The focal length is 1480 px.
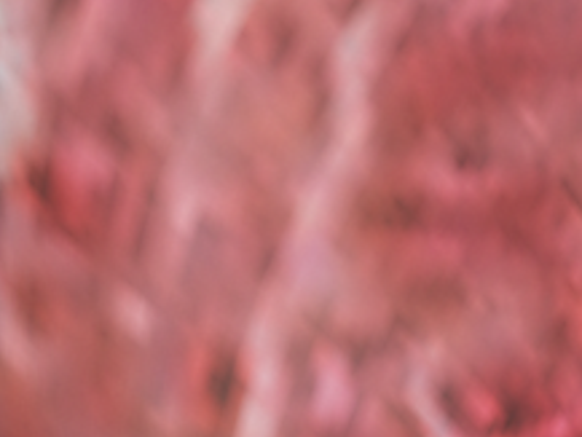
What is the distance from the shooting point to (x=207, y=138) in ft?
0.360

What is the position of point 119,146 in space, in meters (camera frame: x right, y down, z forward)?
(-0.013, -0.005, 0.111)

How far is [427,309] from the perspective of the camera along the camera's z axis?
0.114 m

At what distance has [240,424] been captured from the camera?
121 millimetres

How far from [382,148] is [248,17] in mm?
14

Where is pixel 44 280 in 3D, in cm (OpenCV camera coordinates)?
(-1.9, 0.5, 11.7)

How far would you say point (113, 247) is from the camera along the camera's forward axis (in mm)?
115

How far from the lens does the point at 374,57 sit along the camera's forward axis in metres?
0.106

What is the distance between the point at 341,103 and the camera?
0.353 feet

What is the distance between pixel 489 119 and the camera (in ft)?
0.352

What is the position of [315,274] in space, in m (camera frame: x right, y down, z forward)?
(0.002, 0.004, 0.114)

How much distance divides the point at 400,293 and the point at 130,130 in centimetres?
2.4

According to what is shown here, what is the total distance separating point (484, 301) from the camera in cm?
11.4

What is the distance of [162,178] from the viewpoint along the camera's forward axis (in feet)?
0.366
